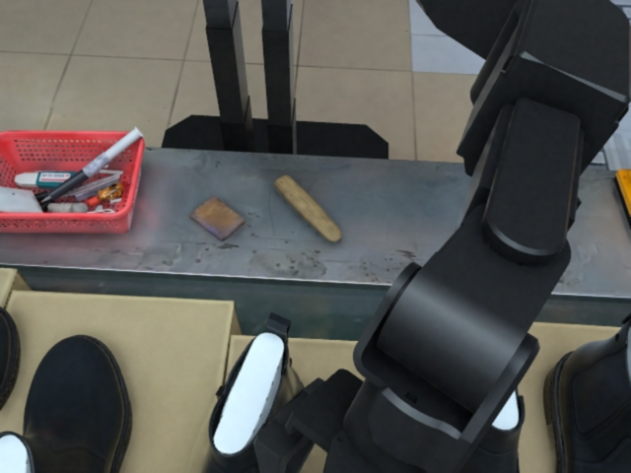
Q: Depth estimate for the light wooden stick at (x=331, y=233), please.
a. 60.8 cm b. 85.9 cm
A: b
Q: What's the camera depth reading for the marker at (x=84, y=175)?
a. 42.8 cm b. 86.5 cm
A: b
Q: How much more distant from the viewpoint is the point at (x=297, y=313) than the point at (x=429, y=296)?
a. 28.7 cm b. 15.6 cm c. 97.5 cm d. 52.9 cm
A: d
